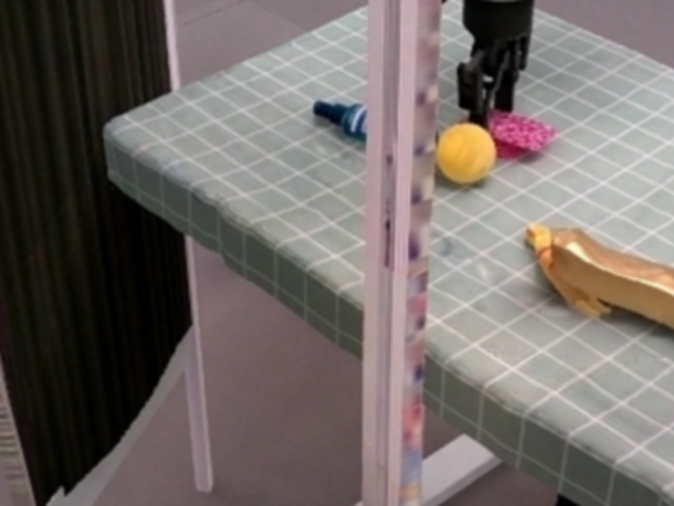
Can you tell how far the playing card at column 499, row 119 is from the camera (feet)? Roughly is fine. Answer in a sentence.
Looking through the camera, the playing card at column 499, row 119 is about 5 ft away.

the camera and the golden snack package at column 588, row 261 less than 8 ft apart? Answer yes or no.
yes

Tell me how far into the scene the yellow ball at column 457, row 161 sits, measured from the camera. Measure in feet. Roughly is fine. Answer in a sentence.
The distance between the lens and the yellow ball at column 457, row 161 is 5 ft.

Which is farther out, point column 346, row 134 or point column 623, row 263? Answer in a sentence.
Comparing point column 346, row 134 with point column 623, row 263, the object at greater depth is point column 346, row 134.

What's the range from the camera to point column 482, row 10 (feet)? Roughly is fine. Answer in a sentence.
Point column 482, row 10 appears at a camera distance of 5 ft.

